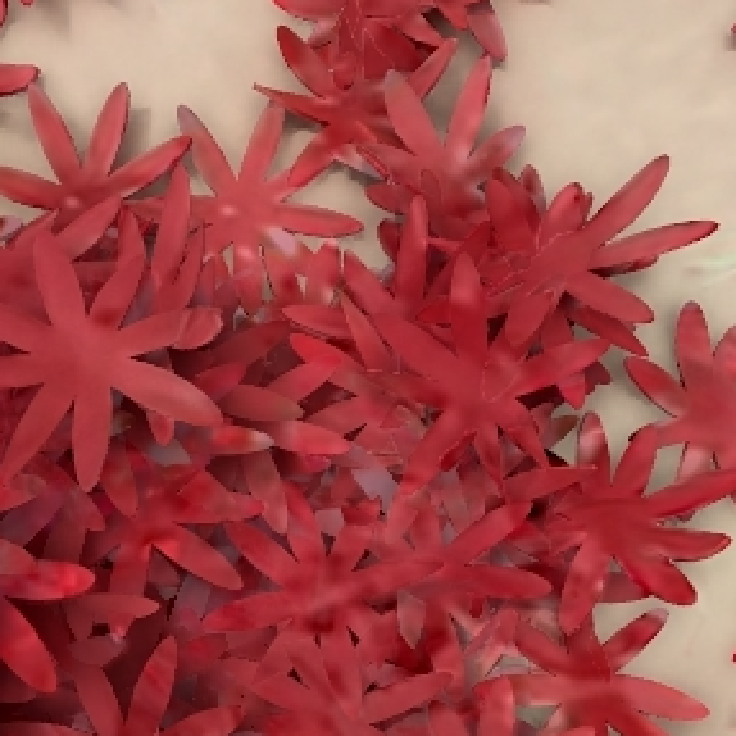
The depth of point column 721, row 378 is 19.6 cm.
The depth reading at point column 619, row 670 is 16.3 cm.
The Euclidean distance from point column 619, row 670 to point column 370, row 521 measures 8.7 cm.
